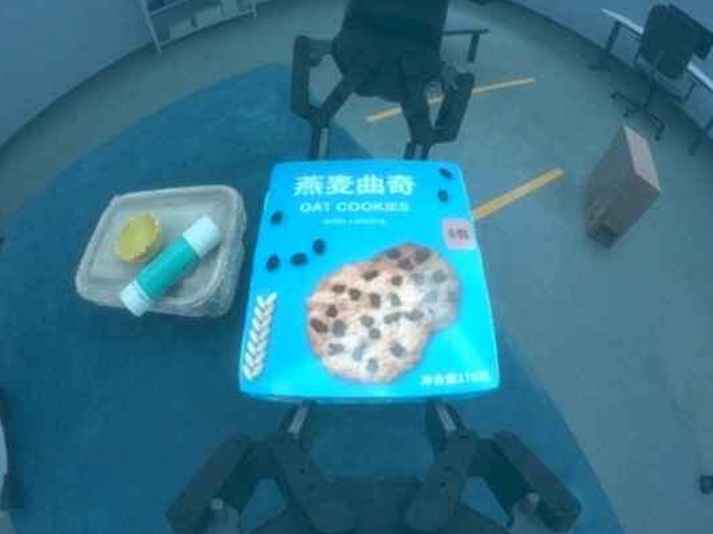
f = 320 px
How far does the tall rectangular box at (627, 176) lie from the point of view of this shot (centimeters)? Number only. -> 89.8
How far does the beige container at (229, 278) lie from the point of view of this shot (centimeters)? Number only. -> 24.6
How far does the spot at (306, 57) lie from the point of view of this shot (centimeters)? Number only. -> 18.5
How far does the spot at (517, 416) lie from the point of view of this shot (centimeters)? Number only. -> 23.1
